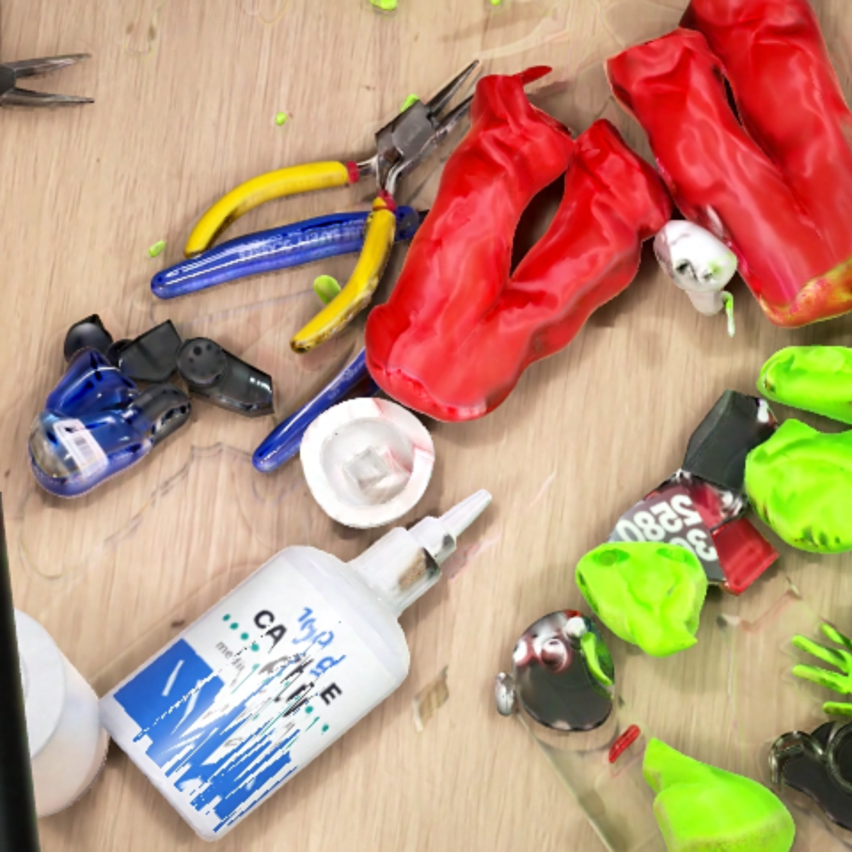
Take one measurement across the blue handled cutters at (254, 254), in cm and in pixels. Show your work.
True size ~ 7.8 cm
Edges: (151, 280), (369, 226)
Size in the image = sqrt((369 - 151)**2 + (280 - 226)**2) = 225 px
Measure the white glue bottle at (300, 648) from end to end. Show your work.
True size ~ 12.0 cm
Edges: (148, 779), (427, 541)
Size in the image = sqrt((427 - 148)**2 + (779 - 541)**2) = 367 px
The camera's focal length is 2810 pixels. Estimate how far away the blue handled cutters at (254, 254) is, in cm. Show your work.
Distance from the camera = focal length * true size / size in the image = 2810 * 7.8 / 225 = 97.4 cm
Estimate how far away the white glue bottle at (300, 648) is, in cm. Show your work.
Distance from the camera = focal length * true size / size in the image = 2810 * 12.0 / 367 = 91.9 cm
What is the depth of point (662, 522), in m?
0.961
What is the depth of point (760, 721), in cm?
95.7
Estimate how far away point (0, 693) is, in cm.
29.7
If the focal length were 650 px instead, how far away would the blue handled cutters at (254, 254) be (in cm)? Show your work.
Distance from the camera = focal length * true size / size in the image = 650 * 7.8 / 225 = 22.5 cm
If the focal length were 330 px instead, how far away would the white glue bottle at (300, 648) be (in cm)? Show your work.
Distance from the camera = focal length * true size / size in the image = 330 * 12.0 / 367 = 10.8 cm
